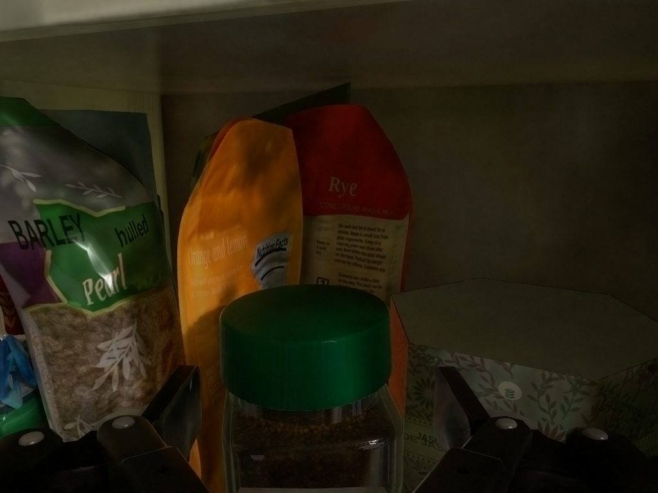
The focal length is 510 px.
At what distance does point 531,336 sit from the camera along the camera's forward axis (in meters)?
0.226

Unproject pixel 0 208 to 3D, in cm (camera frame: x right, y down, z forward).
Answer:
(-16.3, -1.9, 25.2)

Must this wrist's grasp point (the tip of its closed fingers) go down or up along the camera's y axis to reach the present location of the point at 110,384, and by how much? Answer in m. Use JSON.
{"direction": "down", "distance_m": 0.024}

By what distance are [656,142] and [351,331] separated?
1.080 ft

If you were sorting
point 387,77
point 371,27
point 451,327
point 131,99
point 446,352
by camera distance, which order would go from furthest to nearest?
point 131,99 → point 387,77 → point 451,327 → point 446,352 → point 371,27

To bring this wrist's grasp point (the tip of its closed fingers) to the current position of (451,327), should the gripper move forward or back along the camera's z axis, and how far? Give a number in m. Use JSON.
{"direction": "forward", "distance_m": 0.063}

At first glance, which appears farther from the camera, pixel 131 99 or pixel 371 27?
pixel 131 99

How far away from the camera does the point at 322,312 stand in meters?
0.185

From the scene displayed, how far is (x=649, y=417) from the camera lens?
208 mm

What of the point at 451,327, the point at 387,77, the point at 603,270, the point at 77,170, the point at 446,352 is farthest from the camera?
the point at 603,270

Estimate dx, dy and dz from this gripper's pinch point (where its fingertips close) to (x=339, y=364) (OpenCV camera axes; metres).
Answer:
(0.007, -0.009, -0.014)

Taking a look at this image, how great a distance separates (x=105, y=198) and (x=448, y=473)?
0.775 feet

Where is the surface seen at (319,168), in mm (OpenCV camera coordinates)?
(-6, -47, 306)

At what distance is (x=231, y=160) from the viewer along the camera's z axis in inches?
8.94

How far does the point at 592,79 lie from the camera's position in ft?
1.182

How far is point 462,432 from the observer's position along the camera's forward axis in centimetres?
13.3

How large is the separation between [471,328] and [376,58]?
14.6 centimetres

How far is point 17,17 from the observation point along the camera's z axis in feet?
0.636

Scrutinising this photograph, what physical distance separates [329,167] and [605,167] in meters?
0.230

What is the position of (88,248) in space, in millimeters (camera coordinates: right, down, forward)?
(-124, 1, 260)

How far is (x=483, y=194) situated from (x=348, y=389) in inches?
12.10

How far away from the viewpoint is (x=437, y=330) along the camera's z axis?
235mm

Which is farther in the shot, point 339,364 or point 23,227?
point 23,227

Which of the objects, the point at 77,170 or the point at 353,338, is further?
the point at 77,170

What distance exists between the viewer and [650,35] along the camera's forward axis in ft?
0.652

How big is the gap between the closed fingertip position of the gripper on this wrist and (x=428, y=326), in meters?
0.083

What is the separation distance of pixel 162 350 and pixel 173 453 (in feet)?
0.622
